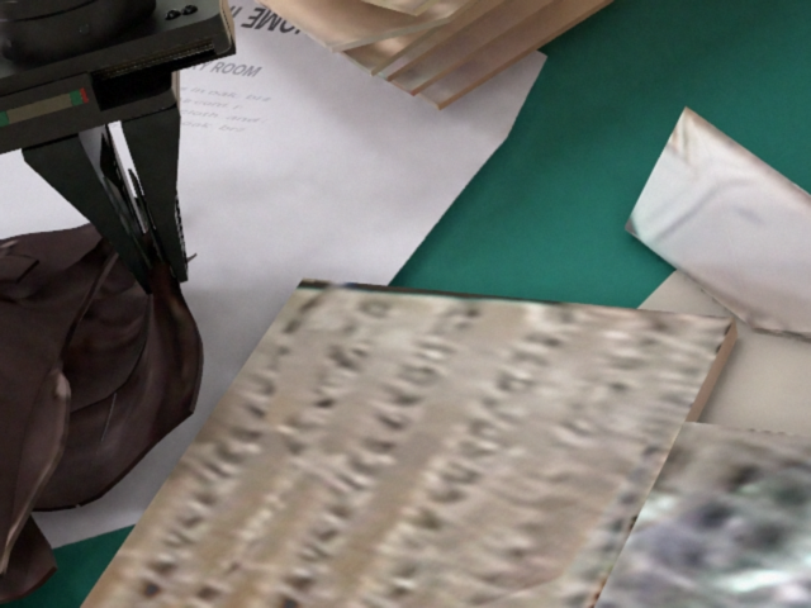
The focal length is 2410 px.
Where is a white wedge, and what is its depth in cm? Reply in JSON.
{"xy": [766, 245], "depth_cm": 86.4}
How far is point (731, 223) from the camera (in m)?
0.874
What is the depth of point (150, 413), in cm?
85.8
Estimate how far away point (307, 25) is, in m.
0.934
